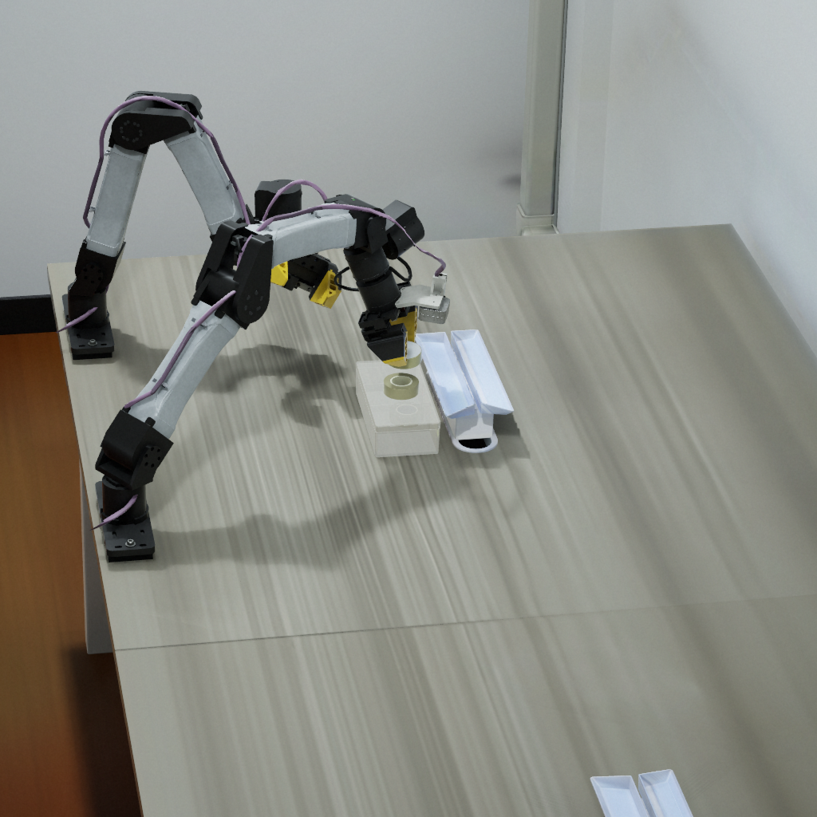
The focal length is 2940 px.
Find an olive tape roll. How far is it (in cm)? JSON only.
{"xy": [408, 387], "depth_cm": 450.1}
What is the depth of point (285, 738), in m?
3.810
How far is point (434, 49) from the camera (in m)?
6.258
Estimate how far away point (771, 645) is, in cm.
403.1
